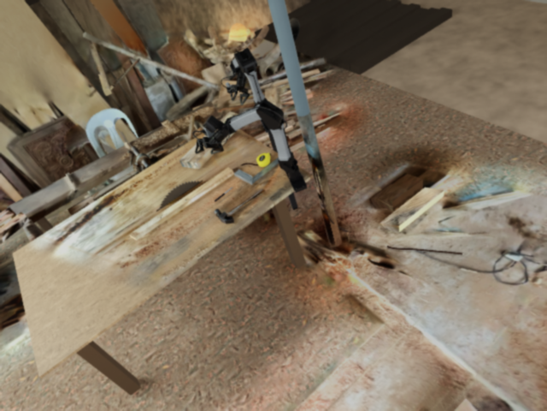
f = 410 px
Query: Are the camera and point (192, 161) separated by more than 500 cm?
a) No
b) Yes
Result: a
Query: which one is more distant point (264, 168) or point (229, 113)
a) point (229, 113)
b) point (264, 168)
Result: a
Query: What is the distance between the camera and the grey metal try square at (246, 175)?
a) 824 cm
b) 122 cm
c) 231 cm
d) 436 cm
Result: c
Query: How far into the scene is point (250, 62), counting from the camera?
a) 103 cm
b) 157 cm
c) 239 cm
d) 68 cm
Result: c
